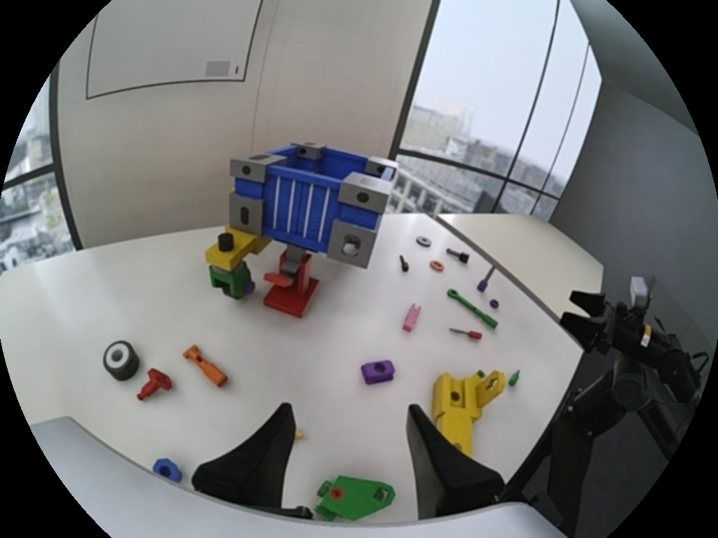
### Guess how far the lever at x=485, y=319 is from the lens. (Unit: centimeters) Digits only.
48.2

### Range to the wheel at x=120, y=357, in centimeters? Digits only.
22.9

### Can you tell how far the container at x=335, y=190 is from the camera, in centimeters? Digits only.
31.0

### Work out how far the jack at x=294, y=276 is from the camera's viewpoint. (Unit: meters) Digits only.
0.390

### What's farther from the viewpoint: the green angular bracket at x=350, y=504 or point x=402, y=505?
point x=402, y=505

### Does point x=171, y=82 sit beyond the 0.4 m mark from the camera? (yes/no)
yes

